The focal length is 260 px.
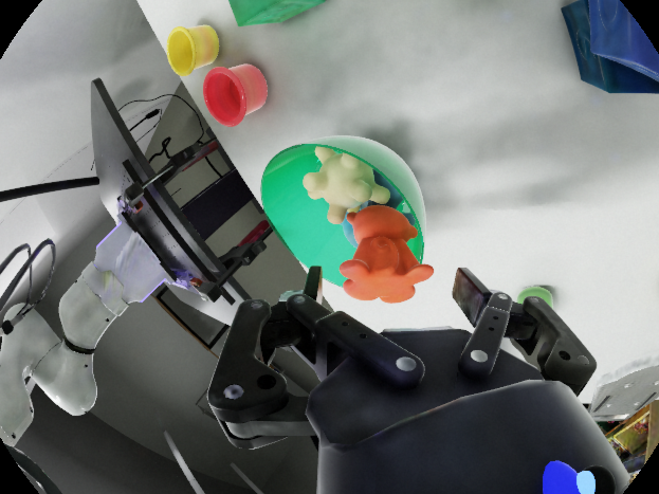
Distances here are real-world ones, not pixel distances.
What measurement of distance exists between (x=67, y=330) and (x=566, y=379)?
0.595 m

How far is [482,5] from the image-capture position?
0.334 feet

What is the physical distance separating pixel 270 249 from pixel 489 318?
1.782 meters

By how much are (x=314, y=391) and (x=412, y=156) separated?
210 mm

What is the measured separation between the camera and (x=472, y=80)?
0.147 meters

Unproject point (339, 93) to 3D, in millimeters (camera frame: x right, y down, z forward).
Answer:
(8, -140, 211)

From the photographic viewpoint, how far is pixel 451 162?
20.2 centimetres

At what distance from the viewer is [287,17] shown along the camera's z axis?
168 millimetres

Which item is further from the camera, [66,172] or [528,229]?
[66,172]

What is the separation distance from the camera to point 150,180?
286mm

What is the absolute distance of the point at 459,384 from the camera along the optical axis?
66mm

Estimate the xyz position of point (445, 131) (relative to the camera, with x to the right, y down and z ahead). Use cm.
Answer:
(9.5, -9.5, 18.7)

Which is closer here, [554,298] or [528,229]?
[528,229]

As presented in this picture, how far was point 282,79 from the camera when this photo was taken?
0.743ft

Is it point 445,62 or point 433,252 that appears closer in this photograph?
point 445,62

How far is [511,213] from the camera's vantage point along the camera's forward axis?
0.198 meters

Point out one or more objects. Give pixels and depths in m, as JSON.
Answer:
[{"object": "yellow cup", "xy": [182, 57], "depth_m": 0.229}, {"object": "orange toy", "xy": [384, 226], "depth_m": 0.199}, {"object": "red cup", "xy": [244, 86], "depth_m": 0.214}]

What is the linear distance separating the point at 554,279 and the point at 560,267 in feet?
0.063
